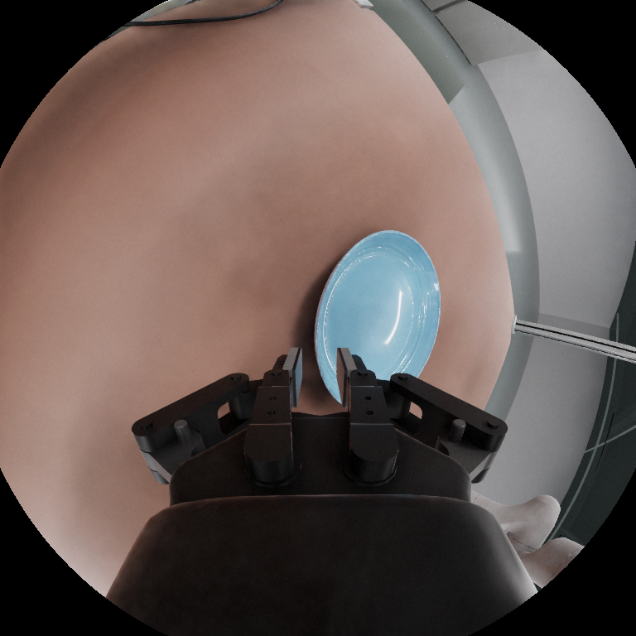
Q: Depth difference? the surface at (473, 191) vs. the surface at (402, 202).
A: 12.0 cm.
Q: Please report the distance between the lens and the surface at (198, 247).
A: 16.0 cm.
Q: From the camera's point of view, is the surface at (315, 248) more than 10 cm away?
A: Yep.
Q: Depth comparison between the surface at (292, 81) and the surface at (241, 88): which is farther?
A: The surface at (292, 81).
